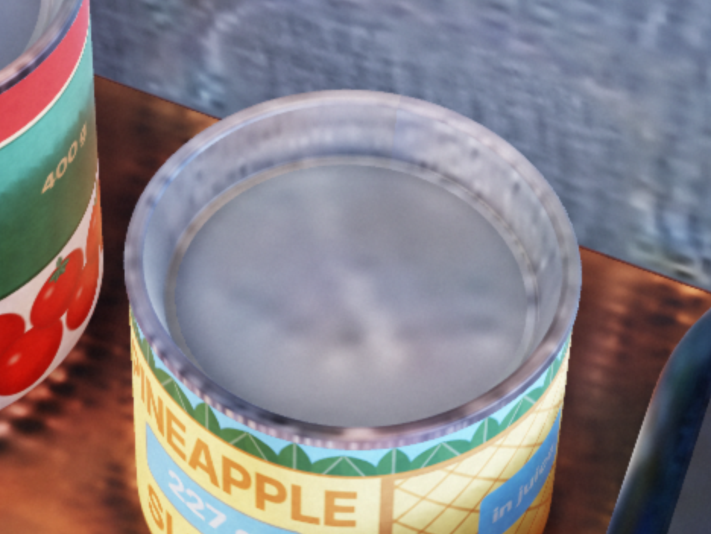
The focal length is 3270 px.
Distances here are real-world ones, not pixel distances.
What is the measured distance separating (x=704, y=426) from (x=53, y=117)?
0.107 m

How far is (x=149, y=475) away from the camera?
501 millimetres

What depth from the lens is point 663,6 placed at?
0.503 meters

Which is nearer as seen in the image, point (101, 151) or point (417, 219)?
point (417, 219)

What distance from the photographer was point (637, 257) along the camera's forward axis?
1.816ft

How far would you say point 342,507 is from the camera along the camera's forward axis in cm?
47.2

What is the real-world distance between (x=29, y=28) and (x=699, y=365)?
112 millimetres

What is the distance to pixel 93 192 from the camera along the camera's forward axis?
1.709ft

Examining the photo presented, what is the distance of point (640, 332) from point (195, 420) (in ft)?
0.332

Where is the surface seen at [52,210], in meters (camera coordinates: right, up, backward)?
(-0.046, 0.009, -0.502)

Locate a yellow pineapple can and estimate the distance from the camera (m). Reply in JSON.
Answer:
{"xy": [331, 225], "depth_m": 0.494}

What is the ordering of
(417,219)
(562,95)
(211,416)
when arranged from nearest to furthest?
(211,416), (417,219), (562,95)

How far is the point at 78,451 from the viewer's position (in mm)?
525

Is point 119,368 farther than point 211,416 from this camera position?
Yes

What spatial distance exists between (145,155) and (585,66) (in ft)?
0.276

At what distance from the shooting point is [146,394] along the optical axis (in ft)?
1.588

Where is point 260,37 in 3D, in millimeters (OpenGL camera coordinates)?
(-16, 39, -550)

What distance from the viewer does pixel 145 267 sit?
477 millimetres
